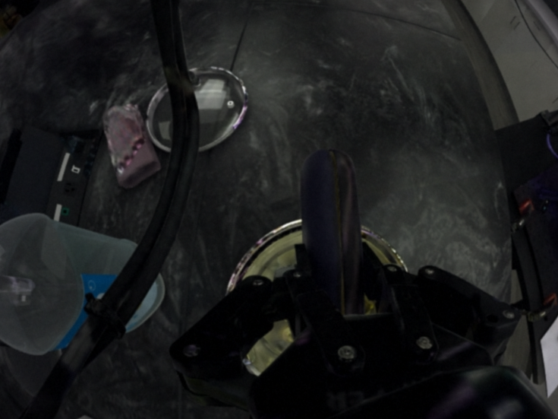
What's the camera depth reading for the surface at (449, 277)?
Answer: 104 mm
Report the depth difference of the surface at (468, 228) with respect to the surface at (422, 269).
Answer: 212 mm
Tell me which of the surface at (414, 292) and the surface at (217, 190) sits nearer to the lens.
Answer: the surface at (414, 292)
